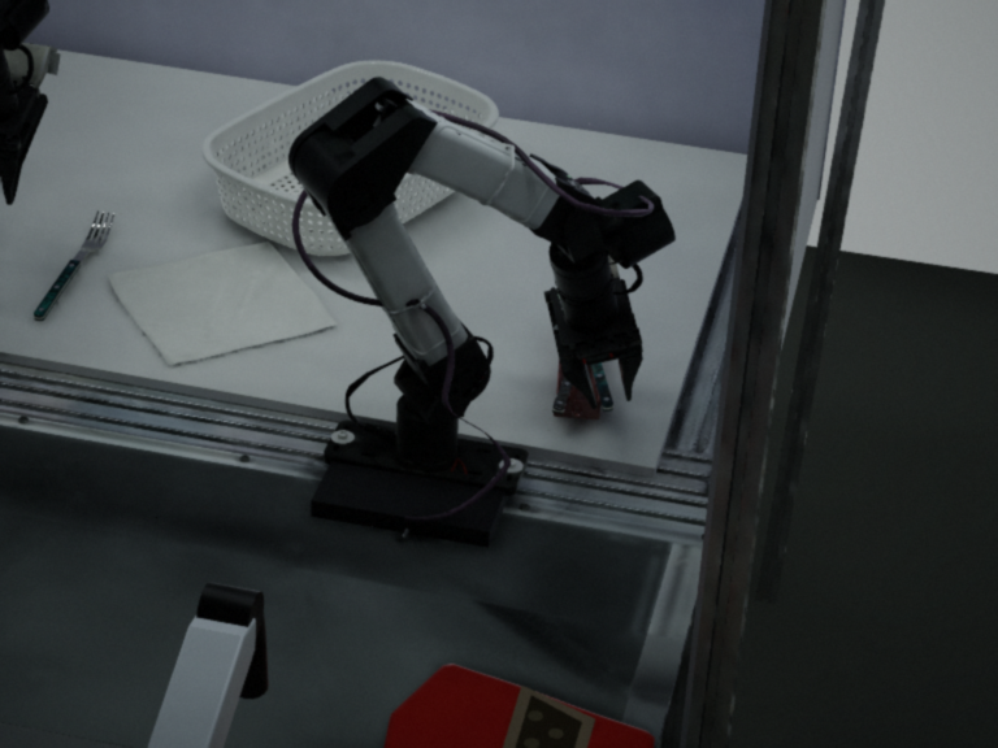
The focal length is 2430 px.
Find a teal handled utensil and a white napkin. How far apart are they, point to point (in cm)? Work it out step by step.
Teal handled utensil: at (89, 247), depth ≈ 281.9 cm
White napkin: at (203, 317), depth ≈ 270.6 cm
Gap across the image ≈ 16.9 cm
Depth gap = 281.9 − 270.6 = 11.3 cm
Total distance = √(gap across the image² + depth gap²) = √(16.9² + 11.3²) = 20.3 cm
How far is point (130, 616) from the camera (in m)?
2.264
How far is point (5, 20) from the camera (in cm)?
256.7
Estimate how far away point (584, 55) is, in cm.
308.5
